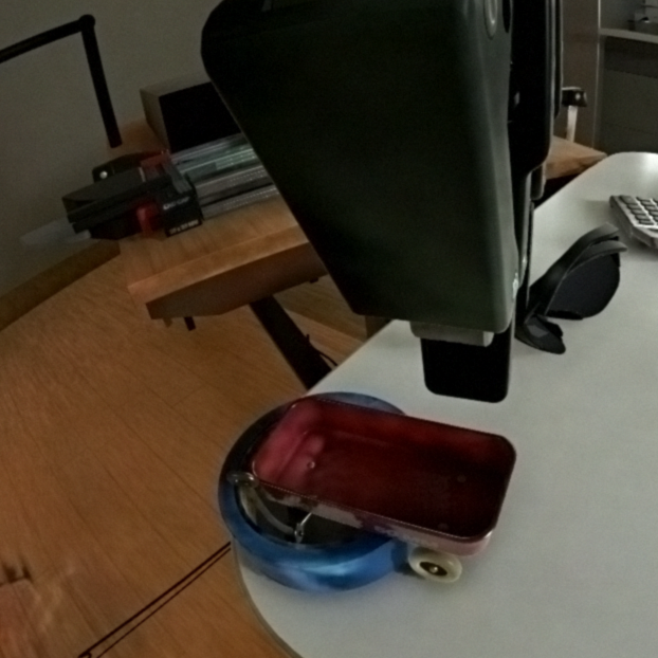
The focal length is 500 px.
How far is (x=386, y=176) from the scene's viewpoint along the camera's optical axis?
5.2 centimetres

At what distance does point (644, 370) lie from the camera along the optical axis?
0.25 metres

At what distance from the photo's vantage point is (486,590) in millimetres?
170

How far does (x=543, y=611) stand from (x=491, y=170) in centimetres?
17.8

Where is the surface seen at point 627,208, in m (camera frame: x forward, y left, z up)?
(0.399, -0.271, 0.122)

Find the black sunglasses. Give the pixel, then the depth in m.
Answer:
[567, 286], 0.316 m

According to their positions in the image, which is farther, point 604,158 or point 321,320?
point 321,320

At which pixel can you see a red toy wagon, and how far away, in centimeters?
[384,492], 18.9 centimeters

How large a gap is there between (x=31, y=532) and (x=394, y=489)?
1332 millimetres

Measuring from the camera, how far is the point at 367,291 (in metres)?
0.08

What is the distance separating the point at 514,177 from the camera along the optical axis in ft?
0.26

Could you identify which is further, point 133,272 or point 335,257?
point 133,272

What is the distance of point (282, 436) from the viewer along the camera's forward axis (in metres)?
0.21

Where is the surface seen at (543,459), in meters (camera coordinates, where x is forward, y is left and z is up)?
(0.217, -0.102, -0.061)

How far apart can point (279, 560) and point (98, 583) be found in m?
1.06

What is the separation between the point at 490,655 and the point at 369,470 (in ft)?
0.29

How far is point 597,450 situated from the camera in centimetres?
21.4

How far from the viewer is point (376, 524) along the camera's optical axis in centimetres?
16.6

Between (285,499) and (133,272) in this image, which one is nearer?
(285,499)
